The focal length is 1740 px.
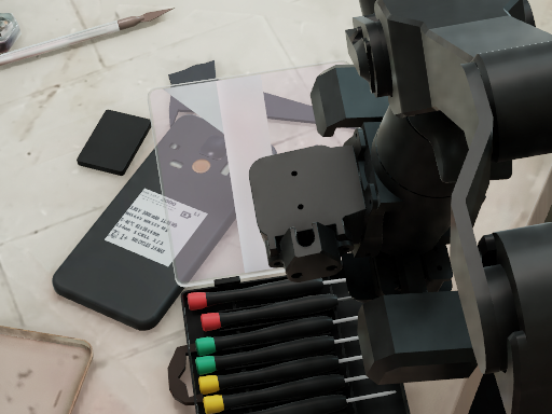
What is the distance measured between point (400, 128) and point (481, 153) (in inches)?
10.15

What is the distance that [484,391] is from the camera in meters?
1.317

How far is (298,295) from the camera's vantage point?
3.441 ft

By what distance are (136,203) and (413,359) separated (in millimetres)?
271

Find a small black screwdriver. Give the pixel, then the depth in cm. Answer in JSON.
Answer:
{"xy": [229, 318], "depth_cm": 103.1}

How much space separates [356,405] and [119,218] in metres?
0.204

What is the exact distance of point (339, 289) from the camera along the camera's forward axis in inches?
41.33

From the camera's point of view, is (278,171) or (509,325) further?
(278,171)

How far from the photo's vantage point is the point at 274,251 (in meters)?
0.896

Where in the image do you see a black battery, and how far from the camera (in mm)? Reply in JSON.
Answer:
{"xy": [115, 142], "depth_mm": 1139}

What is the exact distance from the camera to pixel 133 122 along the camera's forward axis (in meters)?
1.150

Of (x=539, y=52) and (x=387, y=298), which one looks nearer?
(x=539, y=52)

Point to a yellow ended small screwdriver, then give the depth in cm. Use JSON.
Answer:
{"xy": [302, 367], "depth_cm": 100.4}

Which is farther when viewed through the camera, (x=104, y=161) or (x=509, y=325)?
(x=104, y=161)

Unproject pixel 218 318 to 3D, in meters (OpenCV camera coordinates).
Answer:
(-0.034, 0.066, 1.030)

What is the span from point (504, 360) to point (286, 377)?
0.449 m

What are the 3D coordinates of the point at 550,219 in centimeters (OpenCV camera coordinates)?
(23.5, 1.1, 148.5)

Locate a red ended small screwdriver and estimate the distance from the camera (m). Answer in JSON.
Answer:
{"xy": [289, 288], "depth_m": 1.042}

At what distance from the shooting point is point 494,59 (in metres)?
0.612

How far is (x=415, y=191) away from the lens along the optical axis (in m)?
0.874

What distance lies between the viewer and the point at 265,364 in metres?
1.015
